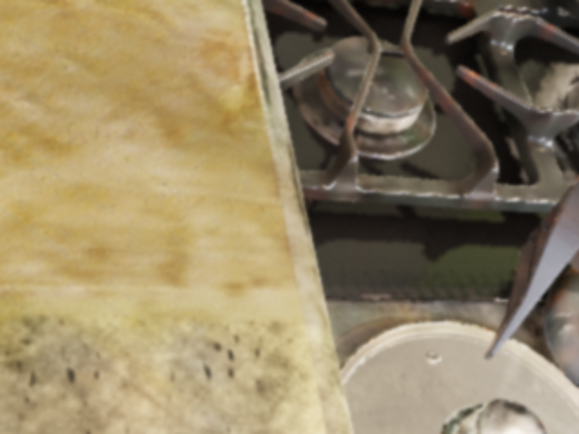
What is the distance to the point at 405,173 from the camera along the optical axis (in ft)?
2.131

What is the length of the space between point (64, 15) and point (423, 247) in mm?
300

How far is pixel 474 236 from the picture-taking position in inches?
24.79

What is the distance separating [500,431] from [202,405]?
0.222 m

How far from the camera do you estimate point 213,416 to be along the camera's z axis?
0.307 metres

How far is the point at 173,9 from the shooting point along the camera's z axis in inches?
16.97

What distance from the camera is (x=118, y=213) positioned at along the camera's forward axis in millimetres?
350

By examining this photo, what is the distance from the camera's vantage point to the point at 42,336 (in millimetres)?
308

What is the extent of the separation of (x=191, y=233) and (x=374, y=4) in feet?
1.515

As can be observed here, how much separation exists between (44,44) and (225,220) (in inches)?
4.58

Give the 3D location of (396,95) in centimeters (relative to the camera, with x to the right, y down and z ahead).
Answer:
(7.6, -8.6, 65.1)

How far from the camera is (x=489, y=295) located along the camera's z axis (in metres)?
0.600

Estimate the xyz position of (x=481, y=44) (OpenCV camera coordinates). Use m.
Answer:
(0.153, -0.137, 0.731)

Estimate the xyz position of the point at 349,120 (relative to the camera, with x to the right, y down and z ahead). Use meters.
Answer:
(0.038, -0.061, 0.584)

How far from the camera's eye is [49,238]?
13.14 inches

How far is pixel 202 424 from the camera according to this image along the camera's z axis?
11.98 inches
